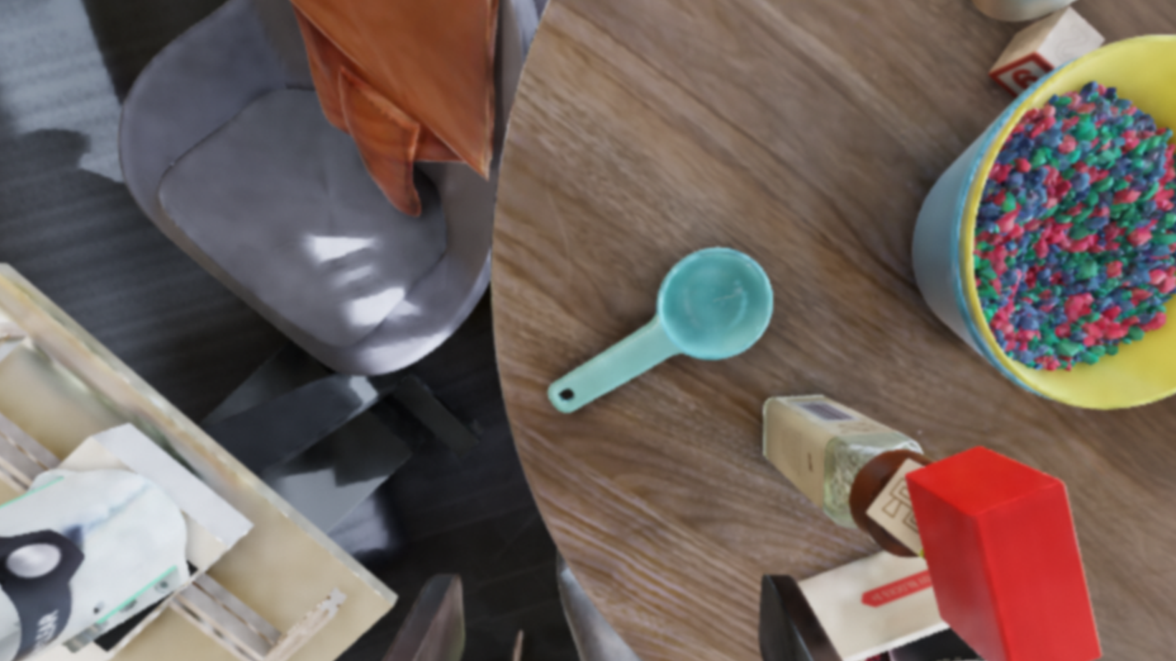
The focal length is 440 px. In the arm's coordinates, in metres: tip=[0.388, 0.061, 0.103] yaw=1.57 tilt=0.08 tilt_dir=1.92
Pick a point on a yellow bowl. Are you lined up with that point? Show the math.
Yellow bowl: at (1170, 71)
Spot straight below the gripper: (588, 401)
Error right in the picture: about 0.281 m
Error up in the picture: about 0.179 m
Picture right, in the arm's axes = (cos(yaw), sin(yaw)) = (cos(1.57), sin(1.57)) = (0.001, 1.000)
Picture up, in the arm's axes = (-sin(yaw), cos(yaw)) = (-1.000, 0.001)
Move = error right * picture right + error up * picture up = 0.281 * (0.001, 1.000) + 0.179 * (-1.000, 0.001) = (-0.179, 0.281) m
Target = tip + move = (0.388, 0.061) + (-0.179, 0.281) = (0.209, 0.342) m
Distance to move = sqrt((-0.179)^2 + 0.281^2) = 0.333 m
Lined up (within 0.02 m)? 0.333 >= 0.02, so no
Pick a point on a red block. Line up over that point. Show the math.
Red block: at (981, 565)
Spot straight below the gripper: (588, 401)
Error right in the picture: about 0.108 m
Error up in the picture: about -0.003 m
Picture right, in the arm's axes = (cos(yaw), sin(yaw)) = (cos(1.57), sin(1.57)) = (0.001, 1.000)
Picture up, in the arm's axes = (-sin(yaw), cos(yaw)) = (-1.000, 0.001)
Move = error right * picture right + error up * picture up = 0.108 * (0.001, 1.000) + (-0.003) * (-1.000, 0.001) = (0.003, 0.108) m
Target = tip + move = (0.388, 0.061) + (0.003, 0.108) = (0.391, 0.169) m
Distance to move = sqrt(0.003^2 + 0.108^2) = 0.108 m
Already lined up (within 0.02 m)? 0.108 >= 0.02, so no
